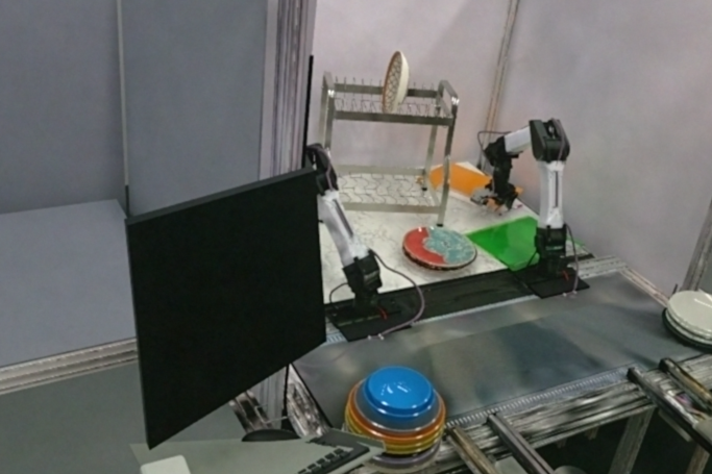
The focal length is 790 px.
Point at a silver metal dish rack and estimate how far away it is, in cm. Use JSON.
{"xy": [431, 120], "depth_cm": 239.8}
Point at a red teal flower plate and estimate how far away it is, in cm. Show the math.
Location: (427, 245)
Edge pixels: (404, 246), (474, 246)
Size in pixels = 474 − 404 = 70 px
Real size ≈ 21.7 cm
Distance from the camera = focal length × real size ÷ size in pixels = 790 × 21.7 ÷ 70 = 244.9 cm
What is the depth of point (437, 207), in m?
2.521
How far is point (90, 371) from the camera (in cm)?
175.8
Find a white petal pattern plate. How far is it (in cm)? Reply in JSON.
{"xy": [391, 86], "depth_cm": 253.3}
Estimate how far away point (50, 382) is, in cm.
170.8
